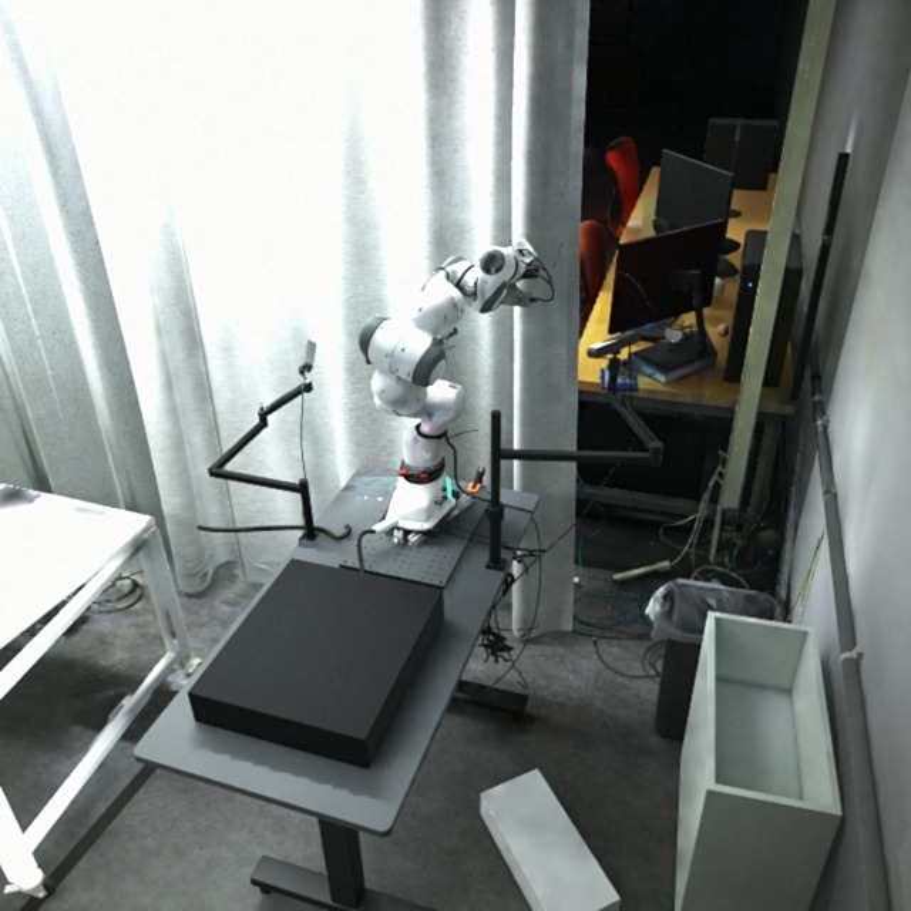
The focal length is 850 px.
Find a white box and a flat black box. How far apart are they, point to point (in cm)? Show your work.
White box: at (511, 814), depth ≈ 256.4 cm
Flat black box: at (348, 651), depth ≈ 192.6 cm
Difference in the image plane ≈ 76.4 cm
Depth difference = 256.4 − 192.6 = 63.8 cm
Distance = √(difference in the image plane² + depth difference²) = √(76.4² + 63.8²) = 99.5 cm
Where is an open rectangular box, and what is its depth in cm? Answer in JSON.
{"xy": [786, 806], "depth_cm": 195.3}
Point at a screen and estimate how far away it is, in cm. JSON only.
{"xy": [683, 272], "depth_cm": 333.1}
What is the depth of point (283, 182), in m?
2.73
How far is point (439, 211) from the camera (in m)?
2.57
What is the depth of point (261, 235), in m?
2.77
